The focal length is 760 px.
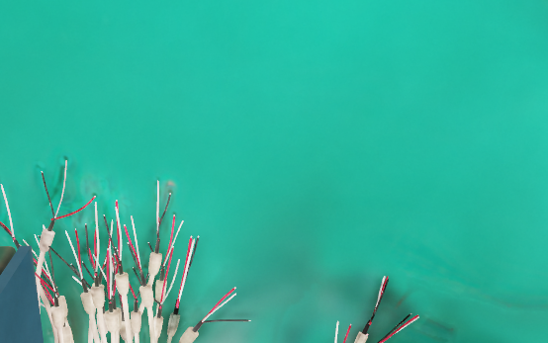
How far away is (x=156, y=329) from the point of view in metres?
0.622

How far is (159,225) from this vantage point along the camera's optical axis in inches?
24.74

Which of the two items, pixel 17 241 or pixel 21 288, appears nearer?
pixel 21 288

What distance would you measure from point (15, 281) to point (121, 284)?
0.496 metres

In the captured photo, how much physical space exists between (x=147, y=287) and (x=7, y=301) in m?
0.500

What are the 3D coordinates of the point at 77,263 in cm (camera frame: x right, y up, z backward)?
(-15.9, -7.4, -61.6)

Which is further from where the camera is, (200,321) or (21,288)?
(200,321)

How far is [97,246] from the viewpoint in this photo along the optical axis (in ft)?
2.005

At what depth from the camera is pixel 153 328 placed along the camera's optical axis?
24.49 inches

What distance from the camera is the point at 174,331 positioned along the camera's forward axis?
25.04 inches

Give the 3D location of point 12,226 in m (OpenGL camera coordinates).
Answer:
(-0.215, -0.045, -0.625)

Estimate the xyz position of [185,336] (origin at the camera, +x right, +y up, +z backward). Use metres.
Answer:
(-0.072, -0.135, -0.624)

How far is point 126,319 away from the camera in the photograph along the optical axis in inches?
24.52

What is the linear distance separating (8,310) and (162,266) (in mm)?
513

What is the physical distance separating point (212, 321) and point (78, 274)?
11.5 cm

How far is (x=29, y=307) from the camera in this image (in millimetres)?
133

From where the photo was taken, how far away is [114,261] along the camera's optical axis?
62.9 cm

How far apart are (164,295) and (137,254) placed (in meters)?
0.046

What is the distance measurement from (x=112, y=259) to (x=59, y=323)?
6.6 cm

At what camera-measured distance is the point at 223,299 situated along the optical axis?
0.612 meters
